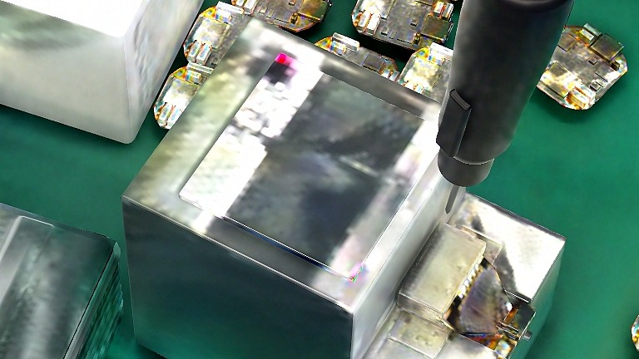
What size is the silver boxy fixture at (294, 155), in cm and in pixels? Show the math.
Actual size ≈ 9.9 cm
Opposite edges: (229, 123), (401, 208)
Size in pixels = √((401 - 229)² + (208 - 123)²) = 192 px
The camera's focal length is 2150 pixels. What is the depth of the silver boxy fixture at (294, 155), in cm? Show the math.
Depth = focal length · actual size / size in pixels = 2150 · 9.9 / 192 = 110.9 cm
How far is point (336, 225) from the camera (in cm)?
106.1
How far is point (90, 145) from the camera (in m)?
1.272
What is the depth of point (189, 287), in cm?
110.8
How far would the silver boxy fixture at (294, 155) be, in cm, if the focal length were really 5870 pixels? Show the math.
Depth = focal length · actual size / size in pixels = 5870 · 9.9 / 192 = 302.7 cm
